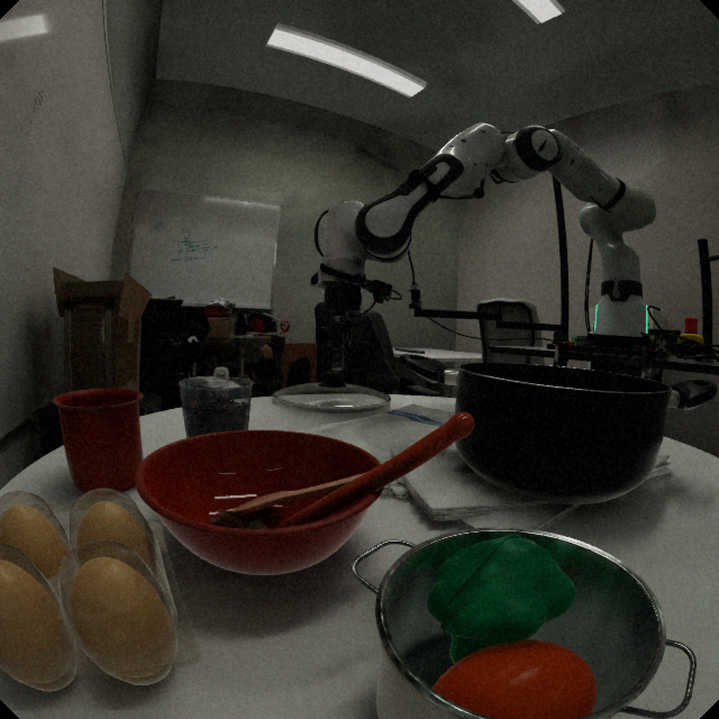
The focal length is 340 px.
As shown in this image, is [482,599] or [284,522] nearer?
[482,599]

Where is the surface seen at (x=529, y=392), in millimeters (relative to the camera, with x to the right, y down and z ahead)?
(131, 26, 240)

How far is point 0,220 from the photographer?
1.541ft

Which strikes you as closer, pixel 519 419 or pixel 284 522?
pixel 284 522

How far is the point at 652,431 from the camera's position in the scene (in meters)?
0.207

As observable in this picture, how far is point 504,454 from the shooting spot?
0.256 metres

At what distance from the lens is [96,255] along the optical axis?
151.4cm

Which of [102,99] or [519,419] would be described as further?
[102,99]

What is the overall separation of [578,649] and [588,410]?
0.564ft

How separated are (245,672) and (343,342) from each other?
22.80 inches

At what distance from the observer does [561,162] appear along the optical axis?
1.969 ft

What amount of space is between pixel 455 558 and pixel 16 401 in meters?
1.188

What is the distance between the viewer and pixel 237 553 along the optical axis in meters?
0.137

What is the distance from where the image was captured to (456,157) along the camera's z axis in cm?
55.3

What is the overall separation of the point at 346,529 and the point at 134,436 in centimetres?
20.9

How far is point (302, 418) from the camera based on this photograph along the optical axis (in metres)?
0.549

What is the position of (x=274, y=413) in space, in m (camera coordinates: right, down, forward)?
(-0.145, 0.093, 0.566)
